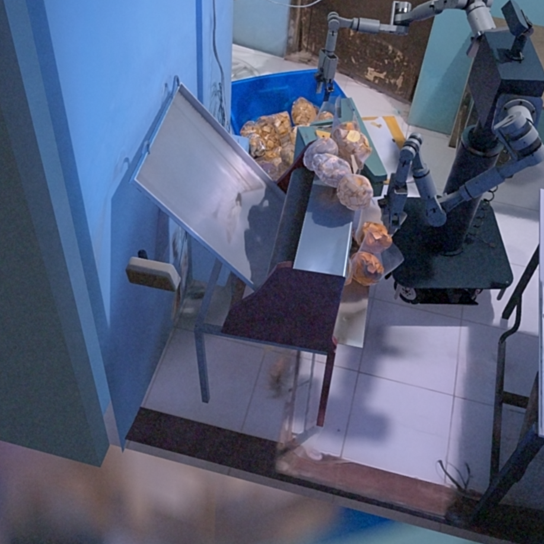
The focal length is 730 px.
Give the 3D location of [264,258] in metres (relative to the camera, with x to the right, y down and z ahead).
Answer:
(-0.024, -0.046, 2.463)

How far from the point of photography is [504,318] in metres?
3.314

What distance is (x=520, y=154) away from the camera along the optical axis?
2290 millimetres

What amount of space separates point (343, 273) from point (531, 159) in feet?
2.337

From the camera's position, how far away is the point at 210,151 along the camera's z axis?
7.855 feet

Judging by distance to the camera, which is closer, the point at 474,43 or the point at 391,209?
the point at 391,209

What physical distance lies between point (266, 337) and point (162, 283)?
583 millimetres

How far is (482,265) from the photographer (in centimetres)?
318.6

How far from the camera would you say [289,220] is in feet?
7.805

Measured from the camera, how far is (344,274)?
2127 mm

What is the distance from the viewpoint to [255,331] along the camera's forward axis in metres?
2.463

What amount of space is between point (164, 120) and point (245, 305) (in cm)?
63.1

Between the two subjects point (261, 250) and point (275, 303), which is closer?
point (275, 303)

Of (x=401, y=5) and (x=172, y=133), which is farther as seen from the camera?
(x=401, y=5)

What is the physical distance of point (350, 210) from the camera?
227.8 cm

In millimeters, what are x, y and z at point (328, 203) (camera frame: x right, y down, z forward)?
(176, -215, 2296)

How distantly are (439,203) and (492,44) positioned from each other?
60.5 cm
